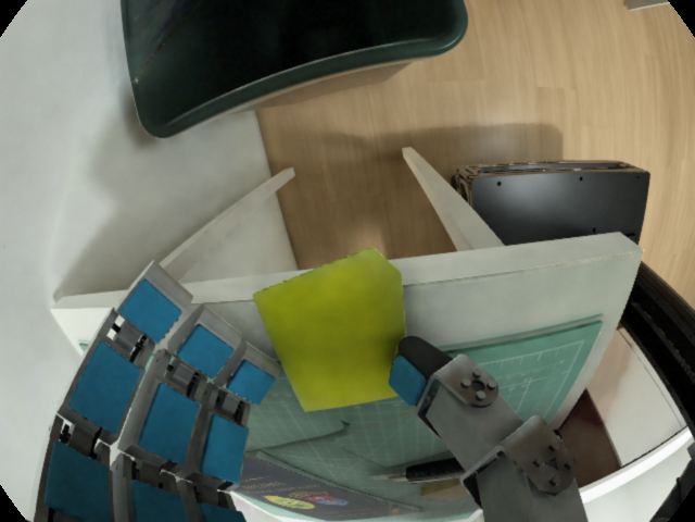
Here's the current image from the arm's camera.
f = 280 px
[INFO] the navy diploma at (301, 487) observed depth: 27.3cm
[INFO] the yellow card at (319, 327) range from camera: 13.3cm
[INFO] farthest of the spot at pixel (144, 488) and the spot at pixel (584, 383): the spot at pixel (584, 383)
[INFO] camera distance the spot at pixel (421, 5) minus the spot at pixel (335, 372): 11.2cm
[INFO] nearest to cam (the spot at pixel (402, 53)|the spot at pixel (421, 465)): the spot at pixel (421, 465)
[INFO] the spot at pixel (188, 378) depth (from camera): 11.4cm
